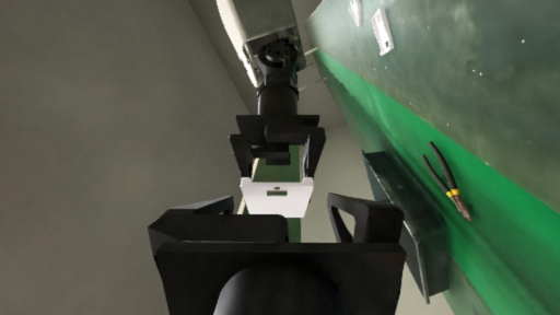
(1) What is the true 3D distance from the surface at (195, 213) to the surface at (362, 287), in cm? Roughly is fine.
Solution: I get 9 centimetres.
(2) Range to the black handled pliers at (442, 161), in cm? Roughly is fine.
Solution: Approximately 38 centimetres.
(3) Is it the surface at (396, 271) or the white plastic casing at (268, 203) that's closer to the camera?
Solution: The surface at (396, 271) is in front.
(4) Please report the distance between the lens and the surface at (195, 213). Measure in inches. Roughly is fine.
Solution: It's about 4 inches away.
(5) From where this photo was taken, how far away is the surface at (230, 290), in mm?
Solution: Estimated at 77 millimetres.
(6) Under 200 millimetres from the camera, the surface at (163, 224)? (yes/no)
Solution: Yes
